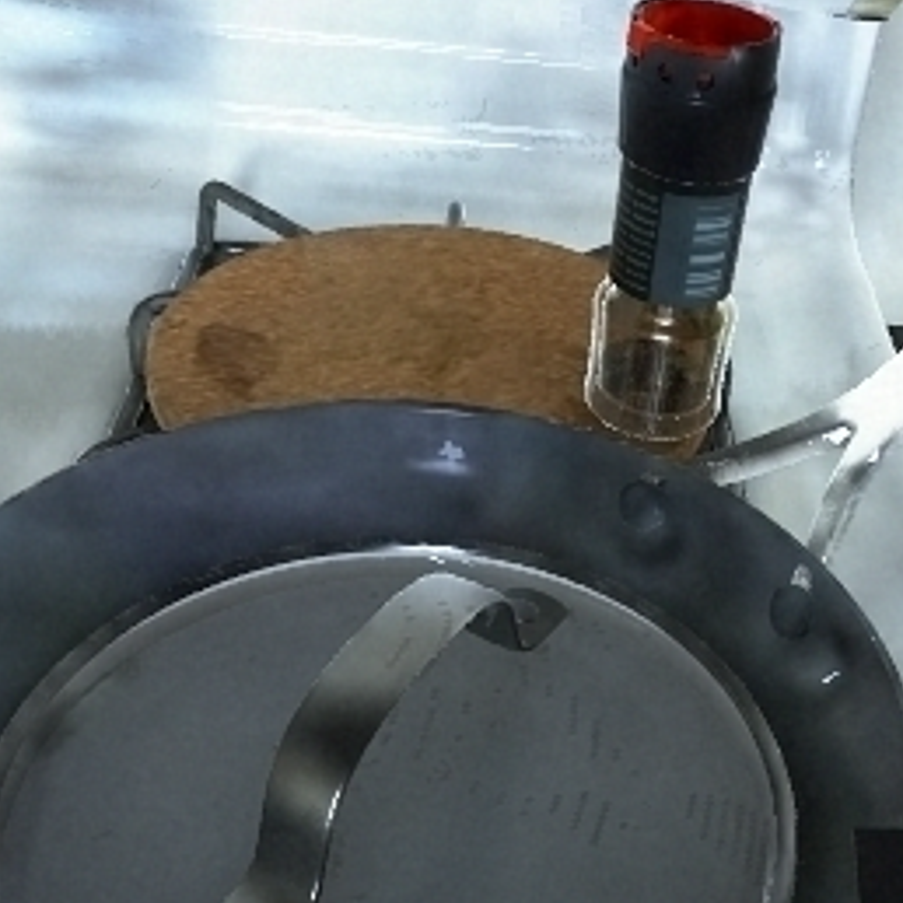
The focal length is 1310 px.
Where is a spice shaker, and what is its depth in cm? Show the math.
Location: (701, 96)
Edges: (636, 437), (712, 0)
Size in pixels = √((712 − 636)² + (437 − 0)²) = 444 px
Physical size ≈ 12.1 cm
Distance = focal length × physical size / size in pixels = 1310 × 12.1 / 444 = 35.7 cm
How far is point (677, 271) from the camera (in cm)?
36.1
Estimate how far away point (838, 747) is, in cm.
28.4
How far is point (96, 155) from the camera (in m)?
0.585
